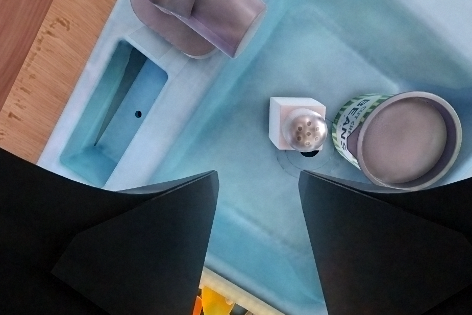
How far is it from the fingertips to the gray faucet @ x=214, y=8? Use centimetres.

The straight-line distance between the gripper tips and the gray faucet @ x=214, y=8 is 7.7cm.

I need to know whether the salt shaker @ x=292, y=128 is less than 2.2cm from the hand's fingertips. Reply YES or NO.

NO

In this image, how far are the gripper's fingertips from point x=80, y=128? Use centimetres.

Measured from the fingertips, point x=80, y=128 is 12.8cm away.

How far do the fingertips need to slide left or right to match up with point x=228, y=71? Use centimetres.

The lateral move that lines the hand up with point x=228, y=71 is 2.0cm to the left.

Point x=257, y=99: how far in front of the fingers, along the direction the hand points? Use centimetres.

In the gripper's forward direction, the gap from the tips to point x=257, y=99 measures 9.5cm.

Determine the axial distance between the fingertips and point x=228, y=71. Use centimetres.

Along the tool axis, point x=228, y=71 sits beyond the tool tip by 7.0cm.

